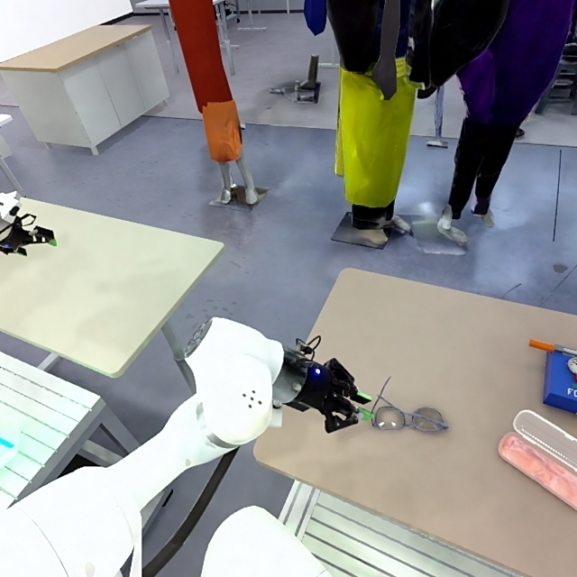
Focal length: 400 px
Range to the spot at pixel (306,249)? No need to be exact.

9 ft.

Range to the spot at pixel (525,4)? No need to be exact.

6 ft.

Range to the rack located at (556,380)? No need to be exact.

3 ft.

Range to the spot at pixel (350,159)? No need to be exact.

8 ft.

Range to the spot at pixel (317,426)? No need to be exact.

3 ft.

